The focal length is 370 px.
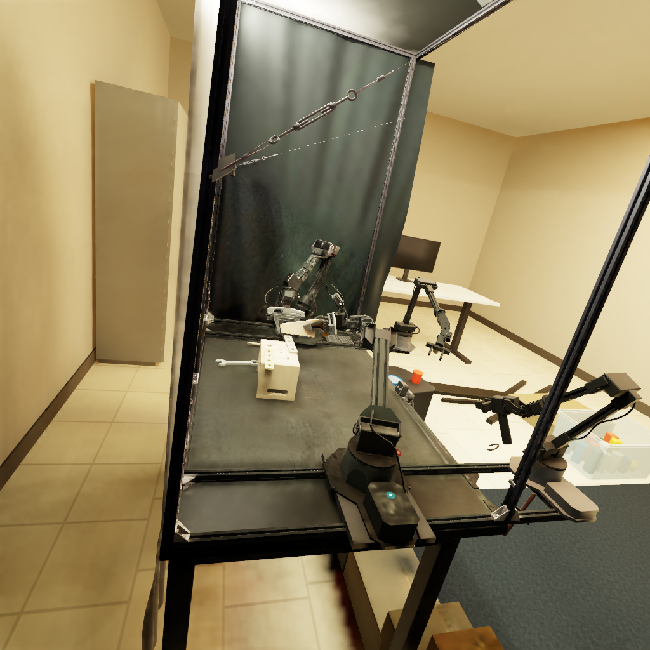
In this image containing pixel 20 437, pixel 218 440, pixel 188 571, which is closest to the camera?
pixel 188 571

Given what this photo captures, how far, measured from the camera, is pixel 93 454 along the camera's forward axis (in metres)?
1.879

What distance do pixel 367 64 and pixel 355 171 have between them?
1.372 feet

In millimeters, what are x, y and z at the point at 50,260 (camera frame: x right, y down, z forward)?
(-1365, -320, 1863)

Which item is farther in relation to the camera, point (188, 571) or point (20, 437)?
point (20, 437)

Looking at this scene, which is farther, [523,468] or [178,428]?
[523,468]

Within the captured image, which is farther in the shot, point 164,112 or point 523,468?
point 164,112

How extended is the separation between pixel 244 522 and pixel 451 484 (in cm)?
55.6

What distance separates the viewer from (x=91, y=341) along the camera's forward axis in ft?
8.576

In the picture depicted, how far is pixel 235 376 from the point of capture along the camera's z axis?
4.359 feet

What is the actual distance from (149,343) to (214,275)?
1.319m

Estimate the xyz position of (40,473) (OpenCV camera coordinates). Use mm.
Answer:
(-1297, 678, 1707)

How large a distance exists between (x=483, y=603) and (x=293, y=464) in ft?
3.896

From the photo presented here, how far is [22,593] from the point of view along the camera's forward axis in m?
1.244

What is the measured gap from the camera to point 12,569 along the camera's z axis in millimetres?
1308

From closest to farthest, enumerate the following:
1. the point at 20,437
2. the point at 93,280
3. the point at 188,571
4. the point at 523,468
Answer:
the point at 188,571 < the point at 523,468 < the point at 20,437 < the point at 93,280

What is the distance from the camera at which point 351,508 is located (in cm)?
81.0

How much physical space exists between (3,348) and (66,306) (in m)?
0.659

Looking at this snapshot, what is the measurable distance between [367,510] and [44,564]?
1309 mm

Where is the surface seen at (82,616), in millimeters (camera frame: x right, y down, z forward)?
(-785, 944, 1215)

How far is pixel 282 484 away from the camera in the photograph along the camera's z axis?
0.883 metres

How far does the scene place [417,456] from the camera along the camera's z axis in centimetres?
108.8

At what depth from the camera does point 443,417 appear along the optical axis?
9.525ft
